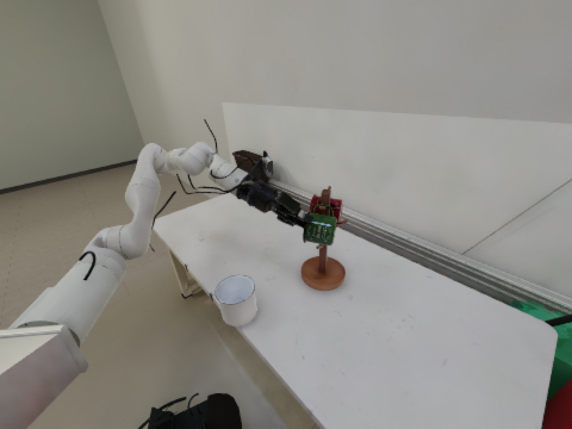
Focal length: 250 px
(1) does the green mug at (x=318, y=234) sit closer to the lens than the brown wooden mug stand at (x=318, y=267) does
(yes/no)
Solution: Yes.
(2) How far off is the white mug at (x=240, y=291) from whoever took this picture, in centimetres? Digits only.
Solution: 74.7
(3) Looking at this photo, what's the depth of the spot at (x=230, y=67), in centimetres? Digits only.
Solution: 159.2
